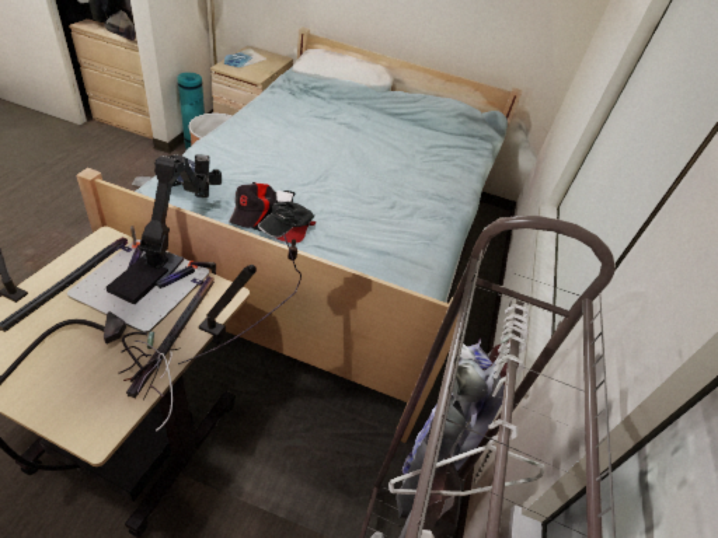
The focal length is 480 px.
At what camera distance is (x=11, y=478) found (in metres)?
2.006

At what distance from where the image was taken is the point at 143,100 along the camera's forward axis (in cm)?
367.8

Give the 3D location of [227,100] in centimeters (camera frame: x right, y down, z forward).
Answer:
(-94.8, -122.2, 350.1)

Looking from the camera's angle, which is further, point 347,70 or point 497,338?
point 347,70

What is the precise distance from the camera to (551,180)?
8.988 feet

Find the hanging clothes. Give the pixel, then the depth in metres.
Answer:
(456, 408), 1.146 metres

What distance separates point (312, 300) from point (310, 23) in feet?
8.000

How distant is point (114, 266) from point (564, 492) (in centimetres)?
166.2

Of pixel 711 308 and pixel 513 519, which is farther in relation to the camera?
pixel 513 519

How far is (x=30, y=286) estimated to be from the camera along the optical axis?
5.566ft

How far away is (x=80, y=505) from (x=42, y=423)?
2.761 ft

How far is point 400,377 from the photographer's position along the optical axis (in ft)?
6.858

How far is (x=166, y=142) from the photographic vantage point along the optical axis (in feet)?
12.279

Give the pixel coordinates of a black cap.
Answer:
(272, 224)

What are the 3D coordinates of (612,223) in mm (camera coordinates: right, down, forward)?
(911, -164, 1743)

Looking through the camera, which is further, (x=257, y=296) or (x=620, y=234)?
(x=257, y=296)

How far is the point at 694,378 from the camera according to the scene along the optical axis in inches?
36.05

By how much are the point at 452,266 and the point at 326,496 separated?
3.817 feet

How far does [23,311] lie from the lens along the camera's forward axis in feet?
5.210
